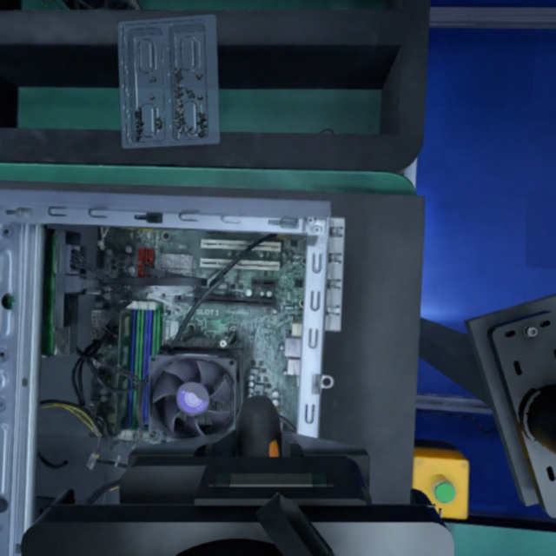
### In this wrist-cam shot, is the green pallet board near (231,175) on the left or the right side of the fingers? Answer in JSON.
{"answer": "left"}

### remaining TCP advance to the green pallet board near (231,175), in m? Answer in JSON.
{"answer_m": 0.248}

